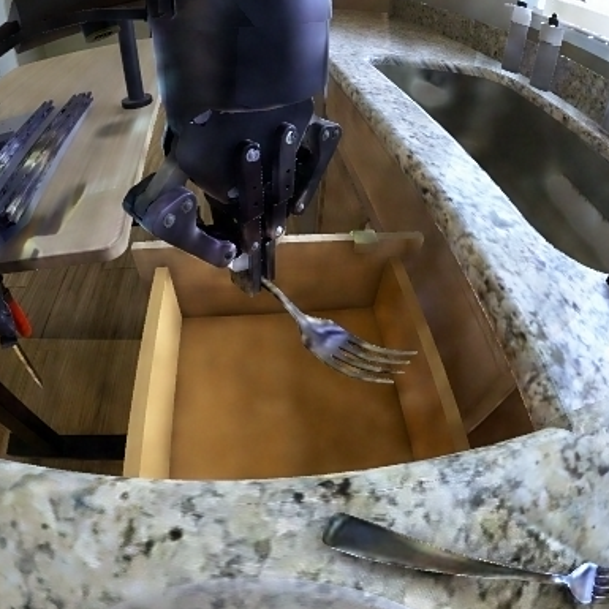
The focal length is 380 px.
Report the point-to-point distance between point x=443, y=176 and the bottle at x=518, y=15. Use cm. Approx. 84.0 cm.
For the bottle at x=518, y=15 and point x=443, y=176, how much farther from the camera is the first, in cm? Approx. 32.8 cm.
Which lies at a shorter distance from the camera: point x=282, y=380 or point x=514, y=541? Point x=514, y=541.
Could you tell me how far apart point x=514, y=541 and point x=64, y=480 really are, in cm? Approx. 23.5 cm.
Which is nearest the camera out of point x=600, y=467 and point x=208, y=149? Point x=208, y=149.
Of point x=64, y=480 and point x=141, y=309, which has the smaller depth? Point x=64, y=480.
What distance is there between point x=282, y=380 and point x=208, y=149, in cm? Approx. 29.3 cm.
